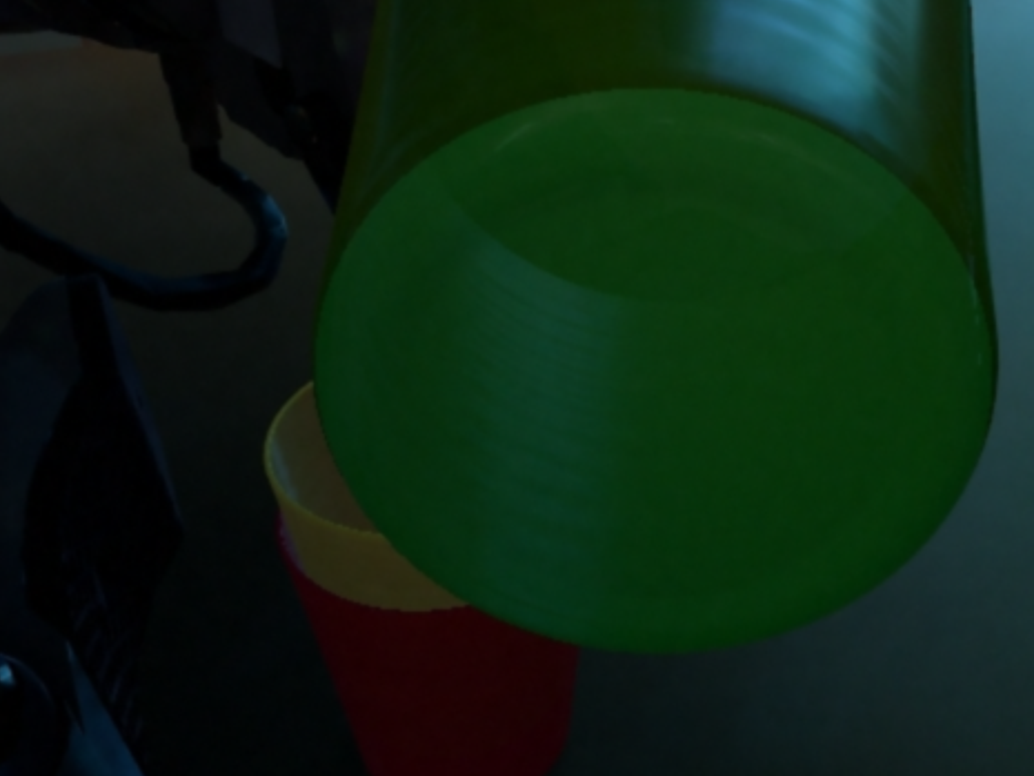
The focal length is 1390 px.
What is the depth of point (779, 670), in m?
0.401
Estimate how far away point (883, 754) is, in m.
0.375
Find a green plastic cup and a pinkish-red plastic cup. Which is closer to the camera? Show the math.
Green plastic cup: at (632, 56), depth ≈ 10.2 cm
Pinkish-red plastic cup: at (488, 732), depth ≈ 33.6 cm
Comparison: 10.2 < 33.6
Closer to the camera: green plastic cup
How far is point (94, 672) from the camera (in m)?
0.093
